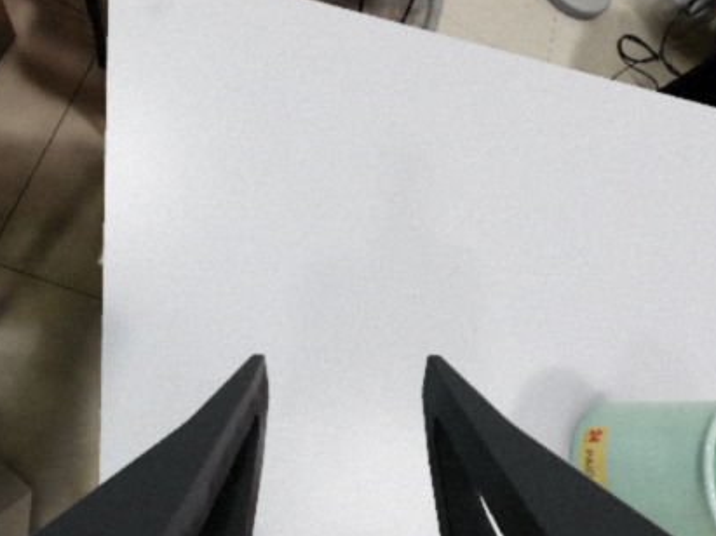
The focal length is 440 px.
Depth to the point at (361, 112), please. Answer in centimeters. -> Approx. 29.5 cm.
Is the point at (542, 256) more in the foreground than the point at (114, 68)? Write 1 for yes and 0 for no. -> 0
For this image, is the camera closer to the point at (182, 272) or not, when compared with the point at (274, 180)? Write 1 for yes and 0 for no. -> 1
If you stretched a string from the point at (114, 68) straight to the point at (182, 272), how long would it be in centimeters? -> Approx. 11.3 cm.
